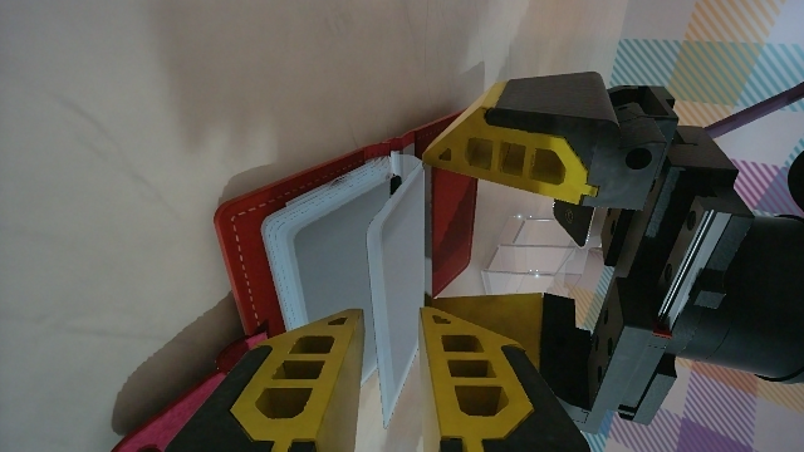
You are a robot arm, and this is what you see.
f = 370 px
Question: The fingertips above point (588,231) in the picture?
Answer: No.

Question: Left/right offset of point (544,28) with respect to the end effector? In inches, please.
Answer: 4.1 inches to the right.

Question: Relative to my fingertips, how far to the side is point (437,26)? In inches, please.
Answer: 0.7 inches to the right.

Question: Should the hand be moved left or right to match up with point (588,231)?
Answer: Right.

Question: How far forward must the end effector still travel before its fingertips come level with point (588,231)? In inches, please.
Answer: 2.9 inches.

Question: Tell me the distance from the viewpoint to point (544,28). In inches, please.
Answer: 10.4 inches.

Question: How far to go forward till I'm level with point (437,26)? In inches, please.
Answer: 3.3 inches.

